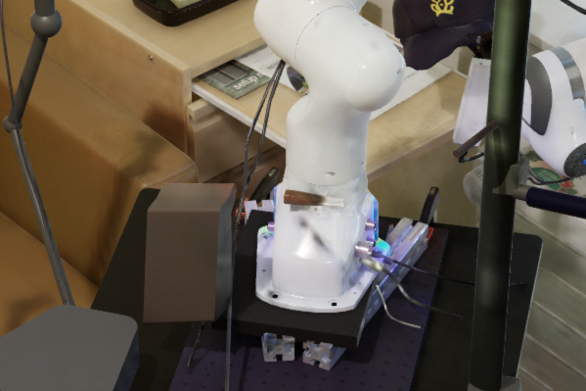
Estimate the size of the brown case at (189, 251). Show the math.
Actual span ≈ 19.2 cm
Edge pixels: (187, 322), (192, 183)
Span in pixels = √((192 − 187)² + (322 − 183)²) = 139 px
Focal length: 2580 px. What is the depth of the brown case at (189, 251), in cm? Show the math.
Distance = focal length × actual span ÷ span in pixels = 2580 × 19.2 ÷ 139 = 356.4 cm
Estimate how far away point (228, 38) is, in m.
4.215
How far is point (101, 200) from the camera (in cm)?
406.2
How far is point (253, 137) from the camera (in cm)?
428.6
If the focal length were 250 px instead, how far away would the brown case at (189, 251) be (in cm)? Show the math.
Distance = focal length × actual span ÷ span in pixels = 250 × 19.2 ÷ 139 = 34.5 cm
